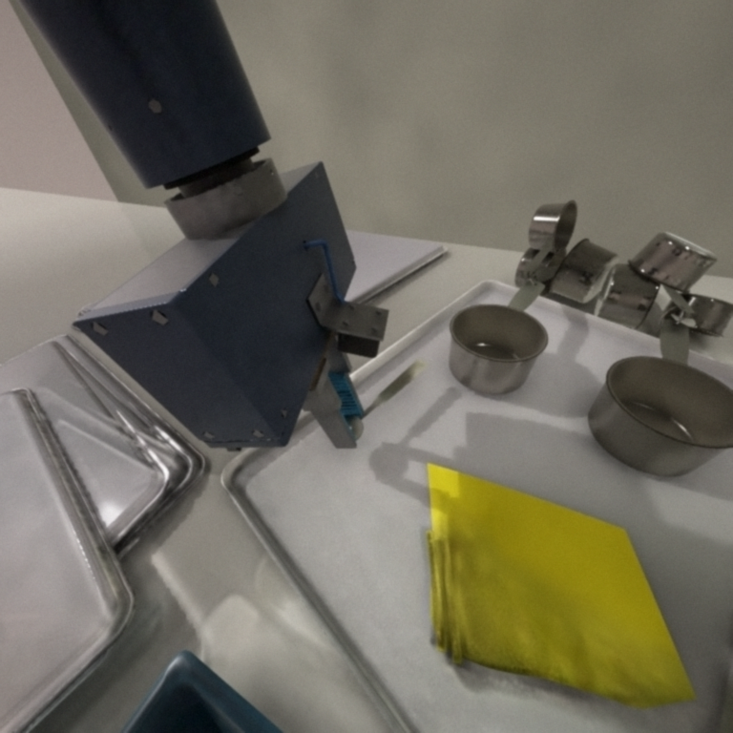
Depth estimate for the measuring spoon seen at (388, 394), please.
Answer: Around 28.7 centimetres.
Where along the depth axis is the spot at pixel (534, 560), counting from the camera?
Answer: Around 20.7 centimetres.
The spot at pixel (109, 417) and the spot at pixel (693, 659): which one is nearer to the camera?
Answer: The spot at pixel (693, 659).
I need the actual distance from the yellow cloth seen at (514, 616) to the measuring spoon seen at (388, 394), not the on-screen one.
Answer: Around 16.9 centimetres.
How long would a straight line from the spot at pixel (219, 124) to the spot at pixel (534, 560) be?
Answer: Around 27.9 centimetres.
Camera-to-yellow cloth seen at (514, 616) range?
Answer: Around 18.8 centimetres.
